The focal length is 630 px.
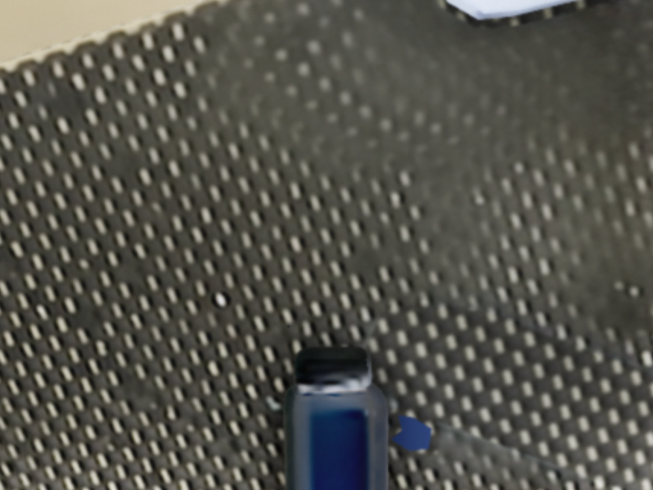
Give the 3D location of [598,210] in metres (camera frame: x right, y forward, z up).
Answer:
(0.072, 0.171, 0.009)

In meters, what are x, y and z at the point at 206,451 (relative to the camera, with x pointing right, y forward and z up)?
(-0.036, 0.188, -0.061)

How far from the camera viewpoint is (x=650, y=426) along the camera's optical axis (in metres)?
0.18

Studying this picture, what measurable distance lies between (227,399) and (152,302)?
0.04 m

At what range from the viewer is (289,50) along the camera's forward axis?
0.16 meters

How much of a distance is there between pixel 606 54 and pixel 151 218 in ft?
0.42

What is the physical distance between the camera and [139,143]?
168 mm

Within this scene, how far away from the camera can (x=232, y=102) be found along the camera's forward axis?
166 mm

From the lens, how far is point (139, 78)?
165 mm

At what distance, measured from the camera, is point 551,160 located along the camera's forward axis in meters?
0.17

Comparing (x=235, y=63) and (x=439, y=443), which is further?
(x=439, y=443)

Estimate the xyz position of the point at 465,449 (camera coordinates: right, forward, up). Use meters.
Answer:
(0.040, 0.187, -0.059)

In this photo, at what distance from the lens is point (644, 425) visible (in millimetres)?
185

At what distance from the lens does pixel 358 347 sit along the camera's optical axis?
17.4 cm

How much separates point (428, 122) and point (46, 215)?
10.7 cm

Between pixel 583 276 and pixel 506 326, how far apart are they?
2.5cm

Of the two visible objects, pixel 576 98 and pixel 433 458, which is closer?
pixel 576 98

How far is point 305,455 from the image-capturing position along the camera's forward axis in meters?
0.17

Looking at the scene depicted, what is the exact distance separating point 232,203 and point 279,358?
0.152 feet

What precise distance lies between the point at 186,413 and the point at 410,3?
129 mm
